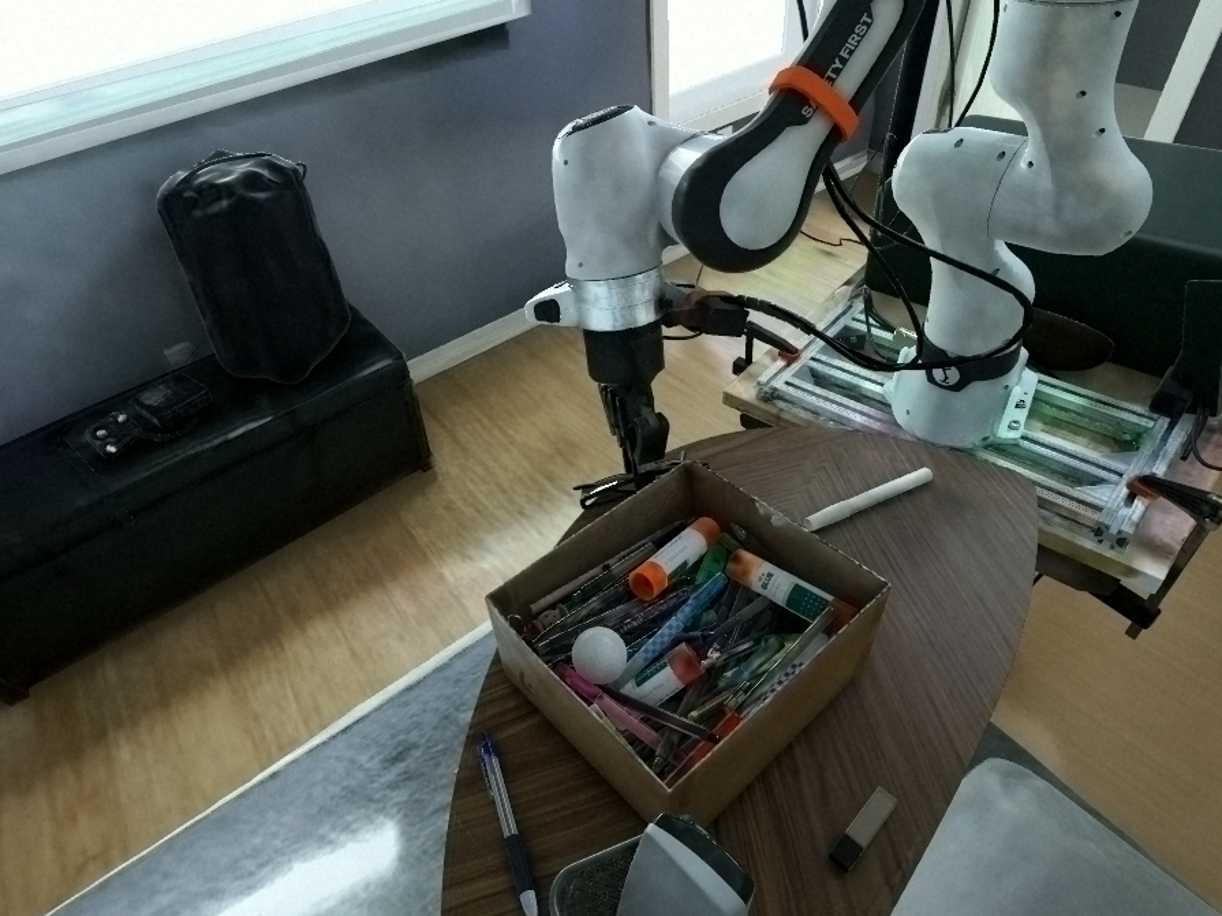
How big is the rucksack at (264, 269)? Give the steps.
Physical size ≈ 55.1 cm
Edges: (215, 150), (307, 373)
Size in the image = √((307 - 215)² + (373 - 150)²) = 241 px
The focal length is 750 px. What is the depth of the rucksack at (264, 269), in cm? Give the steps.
Distance = focal length · physical size / size in the image = 750 · 55.1 / 241 = 171.5 cm
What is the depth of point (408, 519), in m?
2.11
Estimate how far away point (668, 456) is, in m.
0.84
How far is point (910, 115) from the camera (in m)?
1.27
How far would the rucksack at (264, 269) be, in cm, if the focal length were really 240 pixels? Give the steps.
Distance = focal length · physical size / size in the image = 240 · 55.1 / 241 = 54.9 cm
